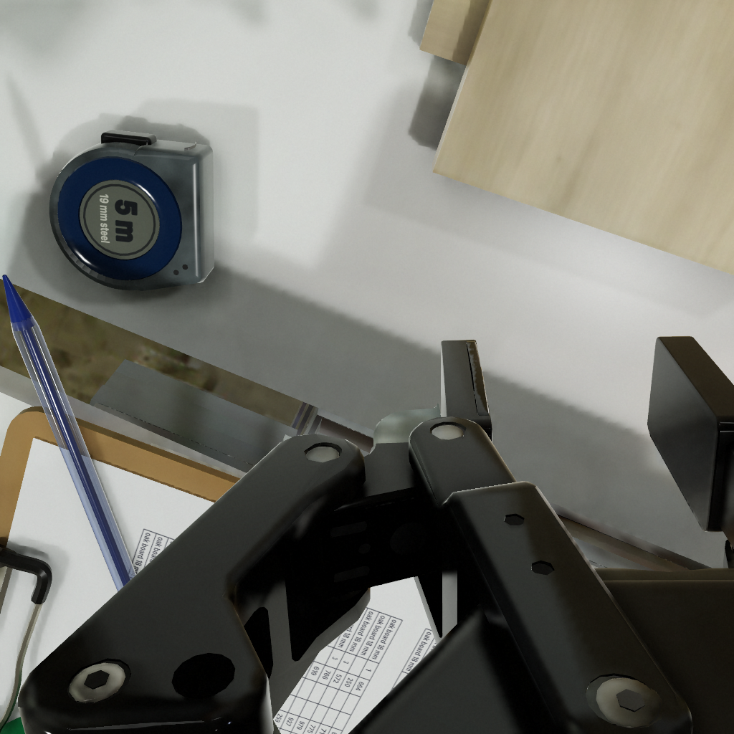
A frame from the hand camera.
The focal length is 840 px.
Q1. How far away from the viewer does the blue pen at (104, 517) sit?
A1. 27.8cm

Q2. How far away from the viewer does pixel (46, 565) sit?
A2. 28.9cm

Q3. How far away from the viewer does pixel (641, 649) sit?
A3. 7.7cm

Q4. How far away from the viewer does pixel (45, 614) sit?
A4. 30.5cm

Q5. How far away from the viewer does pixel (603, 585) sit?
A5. 8.5cm

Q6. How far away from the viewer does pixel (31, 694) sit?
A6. 8.0cm

